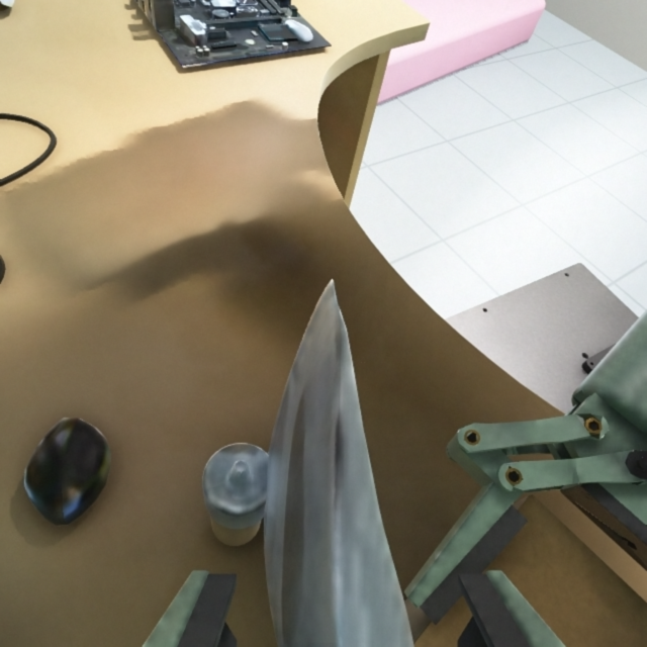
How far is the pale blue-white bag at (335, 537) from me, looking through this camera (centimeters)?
Approx. 10.9 cm.
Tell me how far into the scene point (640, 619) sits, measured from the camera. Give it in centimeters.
Approx. 18.2 cm.
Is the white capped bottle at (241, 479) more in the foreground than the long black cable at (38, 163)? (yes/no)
Yes.
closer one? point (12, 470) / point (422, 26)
Point (12, 470).
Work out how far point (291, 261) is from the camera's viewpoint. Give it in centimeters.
Approx. 36.9 cm.
